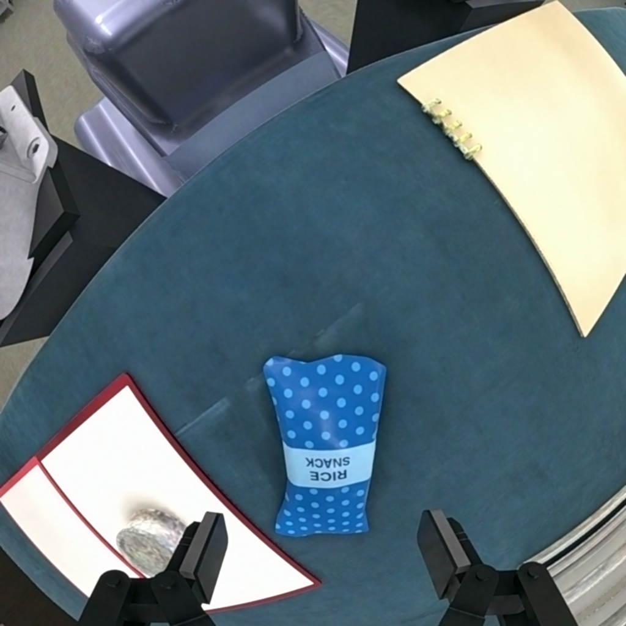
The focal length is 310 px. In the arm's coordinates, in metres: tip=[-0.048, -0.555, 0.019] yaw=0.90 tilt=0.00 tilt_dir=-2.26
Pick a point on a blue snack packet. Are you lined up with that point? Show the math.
Blue snack packet: pixel (323, 450)
Going straight down, the gripper lands at: (321, 475)
Error right in the picture ≈ 0.001 m
Error up in the picture ≈ 0.017 m
Picture right, in the arm's axes = (cos(yaw), sin(yaw)) = (cos(0.90), sin(0.90)) = (0.622, 0.783)
Picture up, in the arm's axes = (-sin(yaw), cos(yaw)) = (-0.783, 0.622)
Move = error right × picture right + error up × picture up = 0.001 × (0.622, 0.783) + 0.017 × (-0.783, 0.622) = (-0.013, 0.011) m
New position = tip + move = (-0.048, -0.555) + (-0.013, 0.011) = (-0.061, -0.544) m
Distance to move = √((-0.013)² + 0.011²) = 0.017 m
Lined up (within 0.02 m)? 0.017 < 0.02, so yes
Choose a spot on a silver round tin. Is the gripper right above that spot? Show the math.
Silver round tin: pixel (142, 519)
Going straight down, the gripper lands at: (321, 475)
Error right in the picture ≈ -0.125 m
Error up in the picture ≈ -0.055 m
Picture right, in the arm's axes = (cos(yaw), sin(yaw)) = (cos(0.90), sin(0.90)) = (0.622, 0.783)
Picture up, in the arm's axes = (-sin(yaw), cos(yaw)) = (-0.783, 0.622)
Move = error right × picture right + error up × picture up = -0.125 × (0.622, 0.783) + (-0.055) × (-0.783, 0.622) = (-0.035, -0.132) m
New position = tip + move = (-0.048, -0.555) + (-0.035, -0.132) = (-0.083, -0.687) m
Distance to move = √((-0.035)² + (-0.132)²) = 0.137 m
Lined up (within 0.02 m)? 0.137 ≥ 0.02, so no
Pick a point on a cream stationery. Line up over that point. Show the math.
Cream stationery: pixel (556, 175)
Going straight down, the gripper lands at: (321, 475)
Error right in the picture ≈ 0.162 m
Error up in the picture ≈ 0.181 m
Picture right, in the arm's axes = (cos(yaw), sin(yaw)) = (cos(0.90), sin(0.90)) = (0.622, 0.783)
Picture up, in the arm's axes = (-sin(yaw), cos(yaw)) = (-0.783, 0.622)
Move = error right × picture right + error up × picture up = 0.162 × (0.622, 0.783) + 0.181 × (-0.783, 0.622) = (-0.041, 0.239) m
New position = tip + move = (-0.048, -0.555) + (-0.041, 0.239) = (-0.089, -0.316) m
Distance to move = √((-0.041)² + 0.239²) = 0.242 m
Lined up before moving (within 0.02 m)? 0.242 ≥ 0.02, so no
